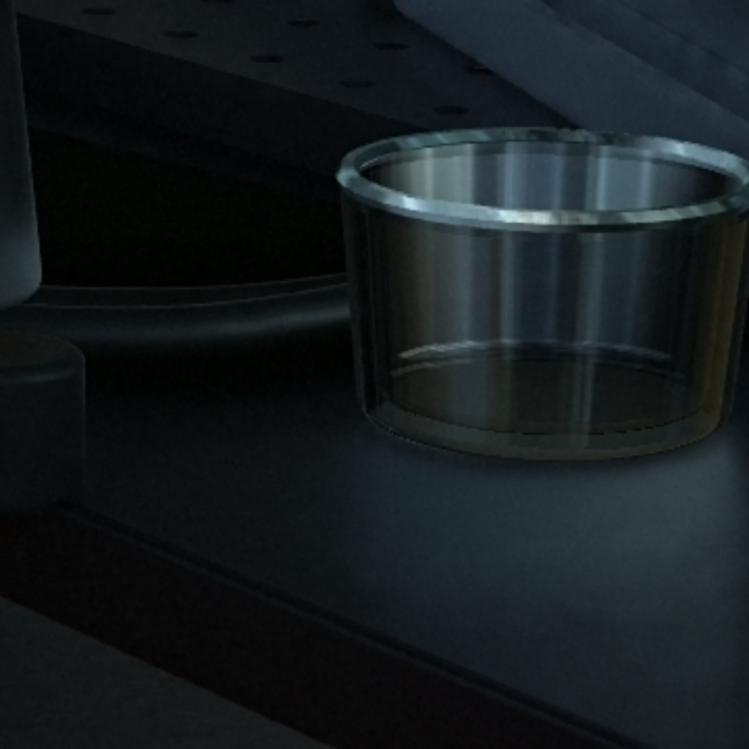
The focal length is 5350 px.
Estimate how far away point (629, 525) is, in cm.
66.9
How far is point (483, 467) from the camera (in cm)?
69.4
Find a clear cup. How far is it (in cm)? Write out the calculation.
Position in the image: (462, 327)
Edge pixels: (349, 294), (748, 294)
Size in the image = 748 - 349 = 399 px
Physical size ~ 5.3 cm
Distance = focal length * physical size / size in the image = 5350 * 5.3 / 399 = 71.1 cm
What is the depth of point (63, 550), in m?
0.67
